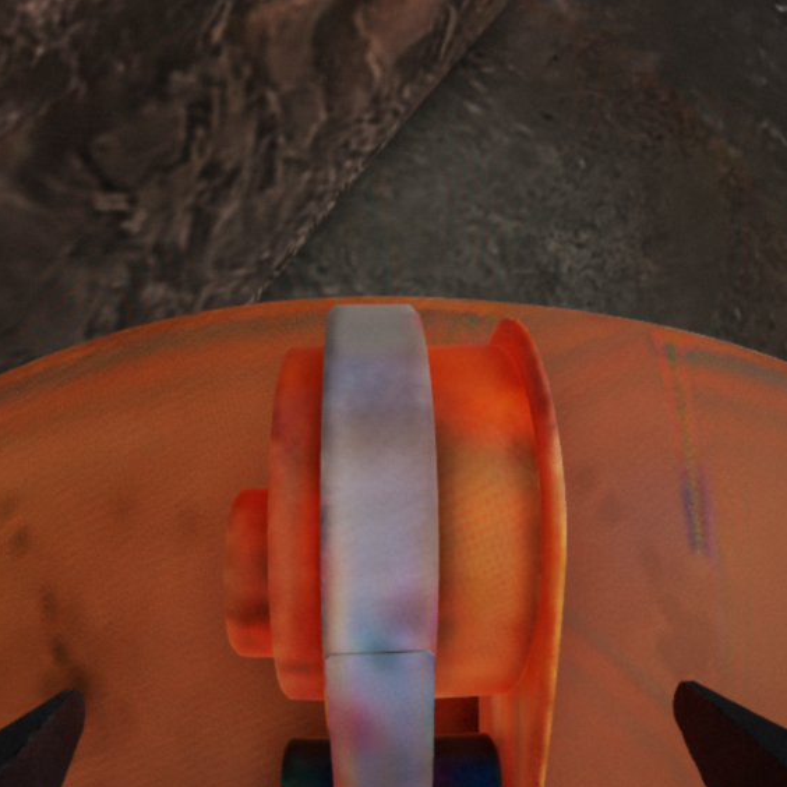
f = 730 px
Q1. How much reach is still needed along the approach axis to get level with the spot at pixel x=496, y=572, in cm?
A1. The approach-axis offset between the TCP and the spot at pixel x=496, y=572 is 1.4 centimetres.

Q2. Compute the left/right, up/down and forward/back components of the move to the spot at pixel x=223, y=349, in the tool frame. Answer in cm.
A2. In the end effector's own frame, reaching the spot at pixel x=223, y=349 takes a move of 4.6 centimetres left, 3.4 centimetres up and 13.2 centimetres forward.

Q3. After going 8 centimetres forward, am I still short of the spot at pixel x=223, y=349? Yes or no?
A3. Yes.

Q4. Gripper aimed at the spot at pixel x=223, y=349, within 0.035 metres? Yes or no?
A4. No.

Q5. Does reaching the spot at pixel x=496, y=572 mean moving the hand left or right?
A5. Compared with the jaws, the spot at pixel x=496, y=572 is off to the right.

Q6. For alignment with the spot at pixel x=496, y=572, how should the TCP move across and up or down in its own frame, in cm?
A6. The sideways and vertical offset from the gripper's axis to the spot at pixel x=496, y=572 is 2.0 centimetres right and 1.4 centimetres up.

